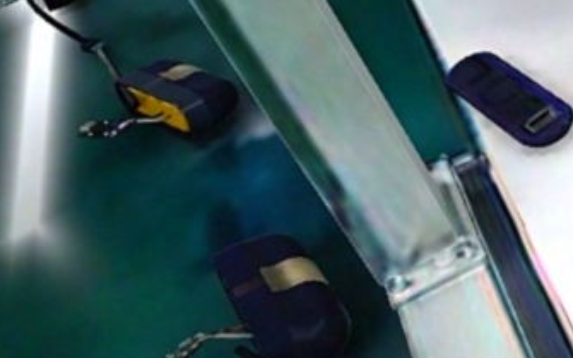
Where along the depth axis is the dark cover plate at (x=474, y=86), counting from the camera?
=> around 61.5 cm
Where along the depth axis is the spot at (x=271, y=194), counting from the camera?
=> around 70.3 cm
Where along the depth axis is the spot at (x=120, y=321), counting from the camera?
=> around 68.4 cm
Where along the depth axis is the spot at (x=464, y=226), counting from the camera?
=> around 53.9 cm
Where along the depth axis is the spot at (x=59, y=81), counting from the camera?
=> around 94.7 cm
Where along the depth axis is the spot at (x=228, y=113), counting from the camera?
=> around 77.5 cm
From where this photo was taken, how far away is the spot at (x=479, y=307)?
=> around 50.3 cm
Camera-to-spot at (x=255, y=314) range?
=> around 57.9 cm
